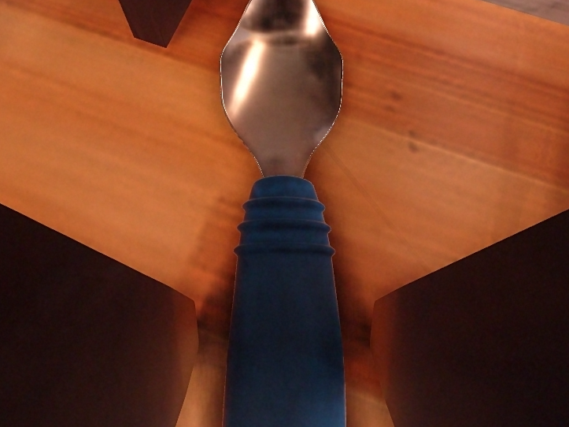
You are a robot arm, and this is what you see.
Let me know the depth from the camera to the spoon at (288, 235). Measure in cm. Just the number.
7.9

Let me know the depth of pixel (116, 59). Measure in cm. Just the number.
10.8

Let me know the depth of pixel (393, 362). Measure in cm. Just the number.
6.9

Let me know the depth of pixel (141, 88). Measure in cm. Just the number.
10.5

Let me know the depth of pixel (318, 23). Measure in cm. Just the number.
10.4

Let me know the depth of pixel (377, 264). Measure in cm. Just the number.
9.3

